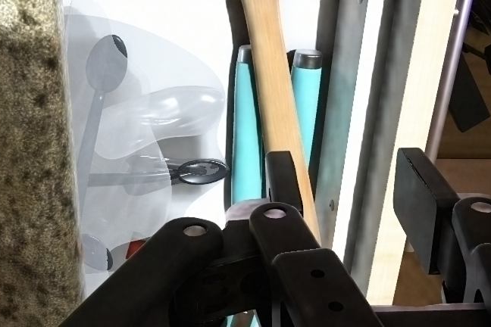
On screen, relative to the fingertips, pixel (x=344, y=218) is lower.
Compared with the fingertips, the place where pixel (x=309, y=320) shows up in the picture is lower.
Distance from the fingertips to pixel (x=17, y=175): 15.0 centimeters.
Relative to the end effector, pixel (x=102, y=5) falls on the left.
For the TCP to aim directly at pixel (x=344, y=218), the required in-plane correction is 3.7 centimeters right and 10.5 centimeters down.
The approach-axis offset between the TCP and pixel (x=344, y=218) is 15.7 centimeters.
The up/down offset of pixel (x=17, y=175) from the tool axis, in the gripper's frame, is 3.1 centimeters down.
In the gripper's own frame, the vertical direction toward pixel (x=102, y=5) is up.
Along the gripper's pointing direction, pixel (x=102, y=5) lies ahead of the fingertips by 18.9 centimeters.
